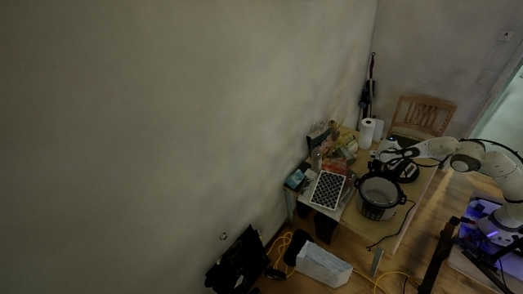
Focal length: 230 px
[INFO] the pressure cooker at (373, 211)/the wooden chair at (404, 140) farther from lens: wooden chair
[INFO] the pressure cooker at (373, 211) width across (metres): 0.31
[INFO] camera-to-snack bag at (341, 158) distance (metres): 1.96
